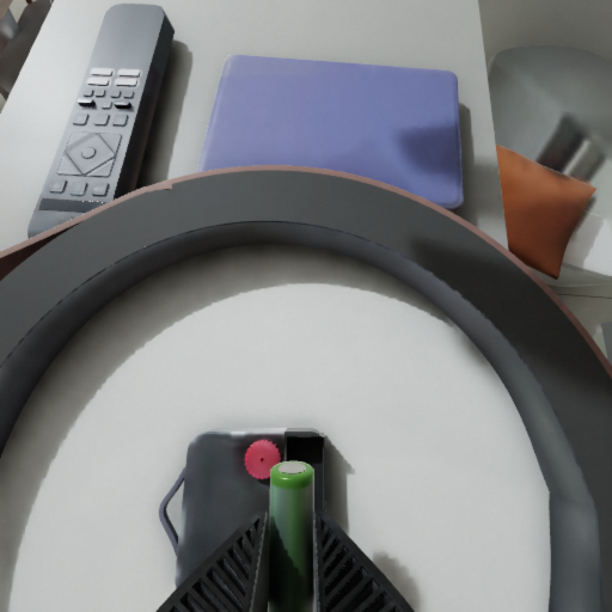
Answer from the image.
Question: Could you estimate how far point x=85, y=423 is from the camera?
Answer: around 5.7in

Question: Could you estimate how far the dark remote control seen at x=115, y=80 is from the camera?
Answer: around 7.9in

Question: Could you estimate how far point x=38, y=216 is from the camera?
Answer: around 6.7in

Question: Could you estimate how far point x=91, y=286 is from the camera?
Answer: around 5.6in

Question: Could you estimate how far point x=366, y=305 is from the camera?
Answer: around 6.2in

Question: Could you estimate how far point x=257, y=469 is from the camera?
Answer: around 4.7in

